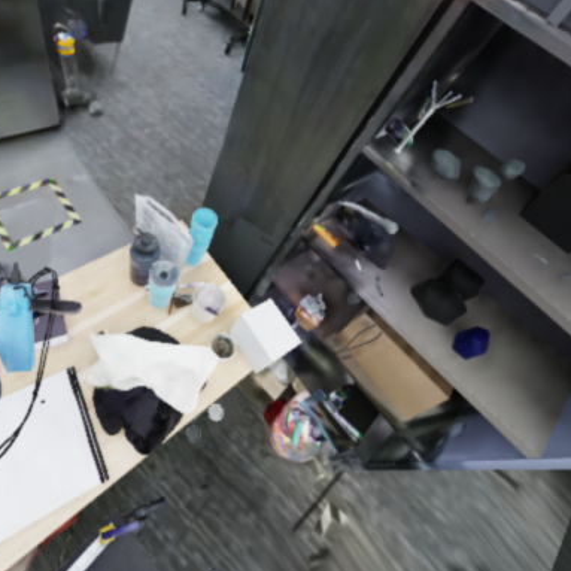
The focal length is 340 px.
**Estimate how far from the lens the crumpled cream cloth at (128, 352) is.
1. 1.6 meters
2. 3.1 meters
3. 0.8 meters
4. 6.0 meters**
3. 0.8 meters

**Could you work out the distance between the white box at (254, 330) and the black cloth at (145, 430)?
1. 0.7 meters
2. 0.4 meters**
2. 0.4 meters

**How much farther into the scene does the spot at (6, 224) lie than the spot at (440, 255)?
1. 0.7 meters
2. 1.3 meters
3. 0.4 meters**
3. 0.4 meters

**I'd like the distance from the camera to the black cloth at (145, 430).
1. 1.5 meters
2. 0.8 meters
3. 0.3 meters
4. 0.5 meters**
2. 0.8 meters

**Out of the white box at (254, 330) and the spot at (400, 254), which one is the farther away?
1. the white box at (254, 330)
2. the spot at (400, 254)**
2. the spot at (400, 254)

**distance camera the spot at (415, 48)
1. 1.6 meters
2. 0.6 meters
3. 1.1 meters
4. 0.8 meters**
4. 0.8 meters

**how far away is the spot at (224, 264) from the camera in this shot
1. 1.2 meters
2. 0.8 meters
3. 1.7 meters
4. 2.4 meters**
3. 1.7 meters

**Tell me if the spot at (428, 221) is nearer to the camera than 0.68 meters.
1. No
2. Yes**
1. No

